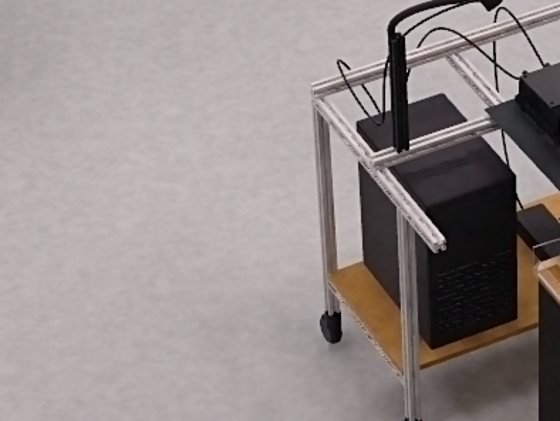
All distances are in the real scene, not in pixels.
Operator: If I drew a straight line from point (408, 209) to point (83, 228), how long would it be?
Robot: about 1.01 m
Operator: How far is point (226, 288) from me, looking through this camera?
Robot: about 5.00 m
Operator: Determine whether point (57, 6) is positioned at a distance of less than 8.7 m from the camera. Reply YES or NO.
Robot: YES
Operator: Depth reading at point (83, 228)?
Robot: about 5.15 m
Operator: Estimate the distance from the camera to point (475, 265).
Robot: about 4.51 m
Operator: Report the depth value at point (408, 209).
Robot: about 4.30 m
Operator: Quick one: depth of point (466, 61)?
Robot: about 4.58 m
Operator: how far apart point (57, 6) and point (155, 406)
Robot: about 1.20 m
